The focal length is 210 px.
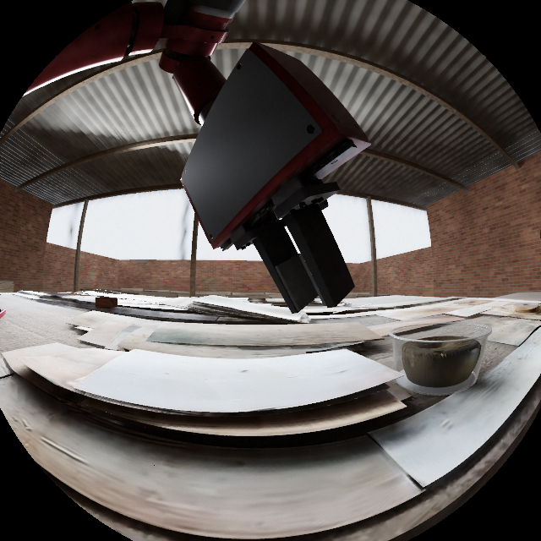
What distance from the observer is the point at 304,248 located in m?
0.119

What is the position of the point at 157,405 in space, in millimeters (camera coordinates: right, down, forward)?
(-82, 98, 114)

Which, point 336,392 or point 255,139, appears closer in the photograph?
point 255,139

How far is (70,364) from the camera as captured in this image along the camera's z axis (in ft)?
0.475

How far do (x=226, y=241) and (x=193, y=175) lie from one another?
67 millimetres

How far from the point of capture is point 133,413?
0.104 meters

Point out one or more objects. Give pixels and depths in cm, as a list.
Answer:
- clear plastic cup (427, 357): 13.9 cm

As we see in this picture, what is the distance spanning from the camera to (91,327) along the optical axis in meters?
0.326

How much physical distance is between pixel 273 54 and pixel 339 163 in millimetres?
77

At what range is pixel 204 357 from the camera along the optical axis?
10.08 inches

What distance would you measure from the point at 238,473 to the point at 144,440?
0.223 feet

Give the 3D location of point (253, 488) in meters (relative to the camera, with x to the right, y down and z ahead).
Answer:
(-0.009, 0.114, 0.067)

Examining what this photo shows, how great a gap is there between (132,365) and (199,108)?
255 mm

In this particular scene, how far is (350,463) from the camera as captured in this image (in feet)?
0.266

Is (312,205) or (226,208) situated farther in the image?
(226,208)

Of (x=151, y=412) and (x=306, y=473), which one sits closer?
(x=306, y=473)

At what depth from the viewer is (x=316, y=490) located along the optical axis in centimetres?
6.3

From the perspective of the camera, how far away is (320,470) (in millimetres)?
79
